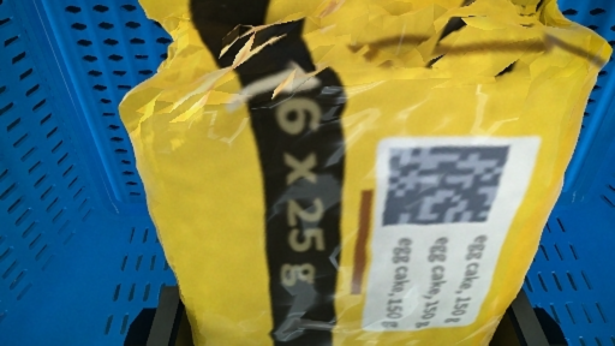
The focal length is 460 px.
checking depth order, the surface at (321, 4) or the surface at (102, 118) nearer the camera?
=> The surface at (321, 4)
Looking at this photo, is the surface at (131, 127) or the surface at (364, 345) farther from where the picture was taken?
=> The surface at (364, 345)
Find the distance between the surface at (493, 282) and the camera.
=> Roughly 0.101 m
Tell me how far into the scene the surface at (569, 53) sits, measured from the camera.
=> Roughly 0.075 m
From this vantage point, how far off is the surface at (345, 6)?
=> Roughly 0.083 m
How much distance lies between the surface at (569, 53) and the surface at (345, 6), point to point?
=> Roughly 0.039 m
